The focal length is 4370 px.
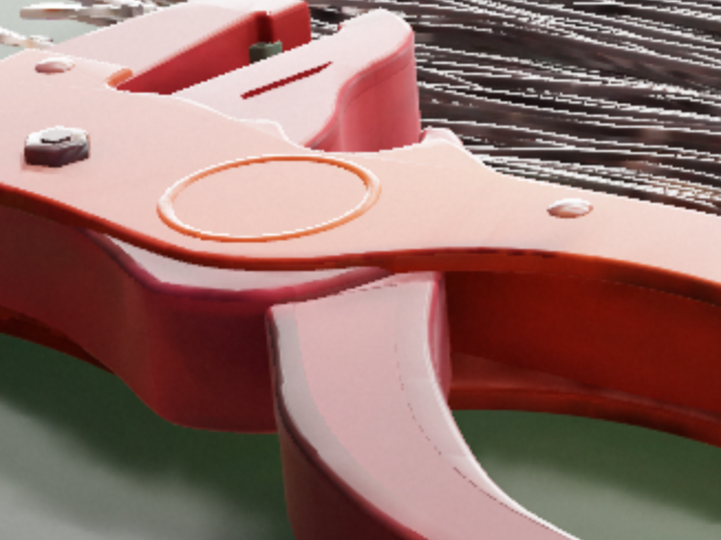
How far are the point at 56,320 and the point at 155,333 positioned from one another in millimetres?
29

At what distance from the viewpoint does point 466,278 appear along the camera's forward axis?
18.14 inches

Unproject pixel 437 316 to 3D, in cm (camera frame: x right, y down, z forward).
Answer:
(0.8, 0.5, 44.6)

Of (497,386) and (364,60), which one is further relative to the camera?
(364,60)

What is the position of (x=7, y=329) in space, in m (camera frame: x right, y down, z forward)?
(-0.039, 0.007, 0.485)

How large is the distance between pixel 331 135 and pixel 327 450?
3.17 inches

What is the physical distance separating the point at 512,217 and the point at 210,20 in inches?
3.07

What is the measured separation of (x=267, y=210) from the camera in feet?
1.524

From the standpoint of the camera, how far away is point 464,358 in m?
0.464

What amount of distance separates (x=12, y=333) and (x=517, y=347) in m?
0.060

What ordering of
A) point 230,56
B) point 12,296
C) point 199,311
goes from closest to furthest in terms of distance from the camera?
point 199,311 < point 12,296 < point 230,56

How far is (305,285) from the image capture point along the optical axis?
44.9 cm

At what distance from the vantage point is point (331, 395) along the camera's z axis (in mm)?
426

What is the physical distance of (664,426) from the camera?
0.448 meters

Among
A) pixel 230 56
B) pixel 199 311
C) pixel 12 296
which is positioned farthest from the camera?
pixel 230 56

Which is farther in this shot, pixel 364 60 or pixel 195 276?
pixel 364 60

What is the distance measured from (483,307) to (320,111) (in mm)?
42

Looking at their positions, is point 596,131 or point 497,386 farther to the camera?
point 596,131

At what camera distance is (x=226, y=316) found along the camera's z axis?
44.9cm

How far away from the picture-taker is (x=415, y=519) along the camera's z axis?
400mm

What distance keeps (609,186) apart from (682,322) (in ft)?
0.225

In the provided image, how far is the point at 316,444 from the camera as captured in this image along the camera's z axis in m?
0.416

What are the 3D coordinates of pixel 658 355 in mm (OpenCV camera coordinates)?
(31, 9, 448)
